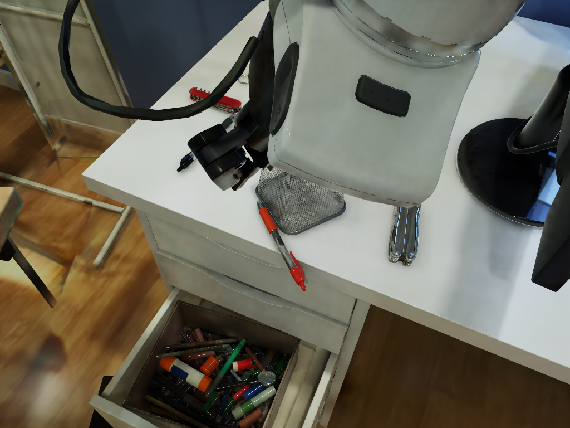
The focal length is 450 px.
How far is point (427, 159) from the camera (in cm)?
16.6
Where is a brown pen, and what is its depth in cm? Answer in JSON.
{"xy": [225, 341], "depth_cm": 81.8}
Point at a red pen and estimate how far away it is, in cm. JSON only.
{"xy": [297, 276], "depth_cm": 52.0}
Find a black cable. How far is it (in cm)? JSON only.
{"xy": [551, 144], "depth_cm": 52.5}
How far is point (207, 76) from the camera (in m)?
0.778
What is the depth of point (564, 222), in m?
0.371
